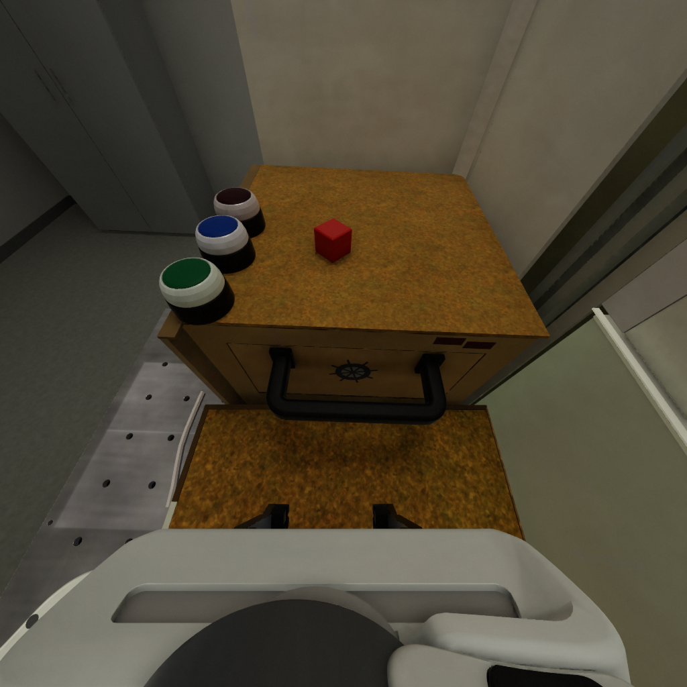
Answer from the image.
In three-dimensional space, how far apart are the spot at pixel (606,23) and the red block at pixel (333,230)?

approx. 310 mm

Which is the far one, the red block at pixel (333,230) or the button at pixel (200,308)?

the red block

Need the farther of the spot at pixel (385,376) and the spot at pixel (480,647) from the camera.

the spot at pixel (385,376)

